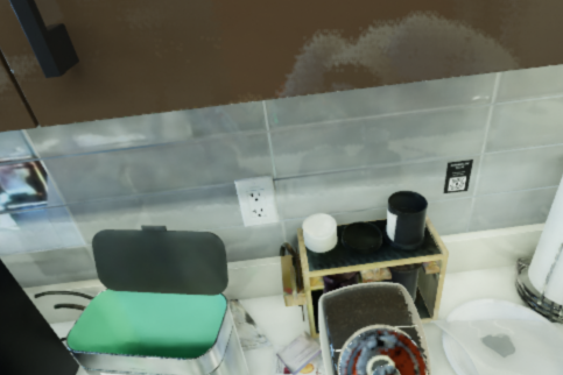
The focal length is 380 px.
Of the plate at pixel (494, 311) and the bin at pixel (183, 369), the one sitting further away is the plate.
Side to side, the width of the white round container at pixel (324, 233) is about 0.06 m.
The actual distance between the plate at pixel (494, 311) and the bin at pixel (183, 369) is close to 0.62 m.
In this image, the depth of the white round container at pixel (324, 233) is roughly 0.70 m.
